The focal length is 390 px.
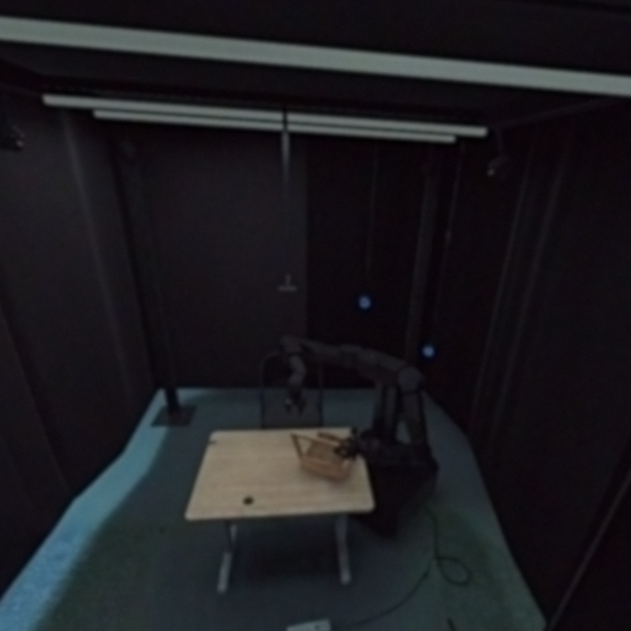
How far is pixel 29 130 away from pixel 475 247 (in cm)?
245.2

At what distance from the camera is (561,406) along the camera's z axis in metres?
1.499

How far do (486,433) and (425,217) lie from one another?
1.536 meters

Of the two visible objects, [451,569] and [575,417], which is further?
[451,569]

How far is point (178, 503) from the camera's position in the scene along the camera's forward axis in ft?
7.897

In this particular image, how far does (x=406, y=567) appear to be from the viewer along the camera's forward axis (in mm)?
1921

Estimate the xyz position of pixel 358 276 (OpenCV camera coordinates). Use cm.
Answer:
(36.6, -27.1, 305.8)

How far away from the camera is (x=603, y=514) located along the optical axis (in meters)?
0.703

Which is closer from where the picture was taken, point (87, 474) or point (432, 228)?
point (87, 474)

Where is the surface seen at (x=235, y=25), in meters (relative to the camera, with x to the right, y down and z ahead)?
(-0.178, -0.681, 1.060)

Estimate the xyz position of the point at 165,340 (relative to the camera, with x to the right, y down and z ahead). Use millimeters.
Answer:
(-1102, 226, 3066)

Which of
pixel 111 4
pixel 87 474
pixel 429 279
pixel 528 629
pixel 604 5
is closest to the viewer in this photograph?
pixel 604 5

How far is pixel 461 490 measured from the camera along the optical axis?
8.034 feet

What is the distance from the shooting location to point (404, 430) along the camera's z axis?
3114 mm

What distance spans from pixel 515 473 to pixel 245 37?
2058 mm

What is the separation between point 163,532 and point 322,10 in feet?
8.071

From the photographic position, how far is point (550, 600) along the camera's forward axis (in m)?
1.438

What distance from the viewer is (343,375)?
3362mm

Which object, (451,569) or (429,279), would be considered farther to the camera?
(429,279)

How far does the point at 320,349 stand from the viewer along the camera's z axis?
216.1 centimetres

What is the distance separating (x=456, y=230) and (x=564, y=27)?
200.9cm

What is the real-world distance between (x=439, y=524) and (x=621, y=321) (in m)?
1.618

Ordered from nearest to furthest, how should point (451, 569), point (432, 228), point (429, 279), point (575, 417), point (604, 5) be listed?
point (604, 5), point (575, 417), point (451, 569), point (432, 228), point (429, 279)
